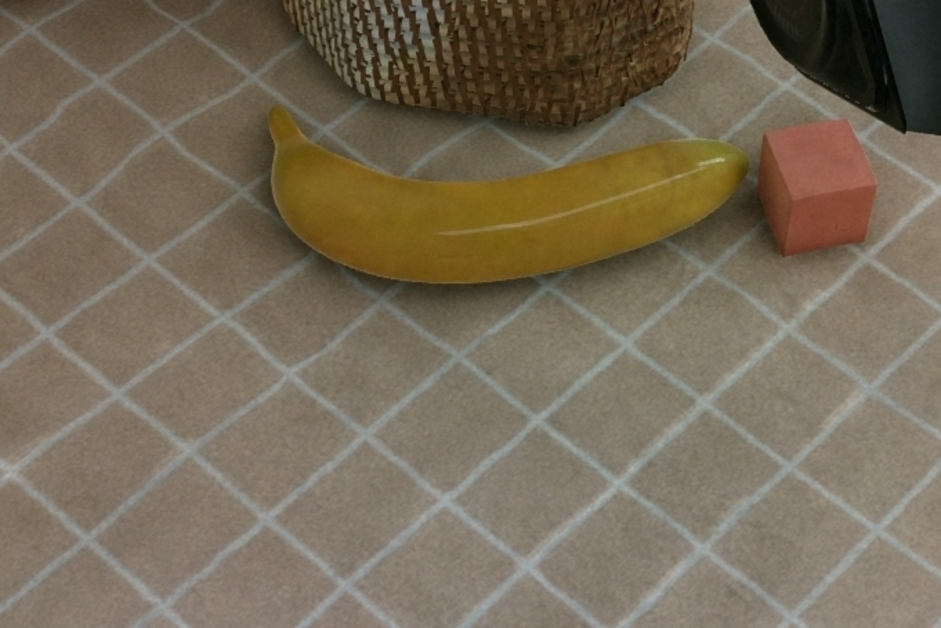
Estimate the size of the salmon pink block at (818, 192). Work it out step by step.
Actual size ≈ 4.8 cm
Edges: (805, 124), (829, 247)
Apparent size = sqrt((829 - 805)^2 + (247 - 124)^2) = 125 px
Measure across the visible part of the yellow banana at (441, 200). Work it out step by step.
Actual size ≈ 16.0 cm
Edges: (272, 188), (699, 220)
Apparent size = sqrt((699 - 272)^2 + (220 - 188)^2) = 428 px
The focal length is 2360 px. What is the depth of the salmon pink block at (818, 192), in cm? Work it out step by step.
Distance from the camera = focal length * actual size / apparent size = 2360 * 4.8 / 125 = 90.6 cm
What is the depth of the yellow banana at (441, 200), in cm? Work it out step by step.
Distance from the camera = focal length * actual size / apparent size = 2360 * 16.0 / 428 = 88.2 cm
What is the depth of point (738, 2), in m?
0.988
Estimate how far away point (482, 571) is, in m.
0.805
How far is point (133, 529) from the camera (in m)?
0.809
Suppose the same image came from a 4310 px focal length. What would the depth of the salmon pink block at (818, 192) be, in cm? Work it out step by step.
Distance from the camera = focal length * actual size / apparent size = 4310 * 4.8 / 125 = 165.5 cm
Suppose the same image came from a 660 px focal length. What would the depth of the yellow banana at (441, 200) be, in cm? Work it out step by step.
Distance from the camera = focal length * actual size / apparent size = 660 * 16.0 / 428 = 24.7 cm
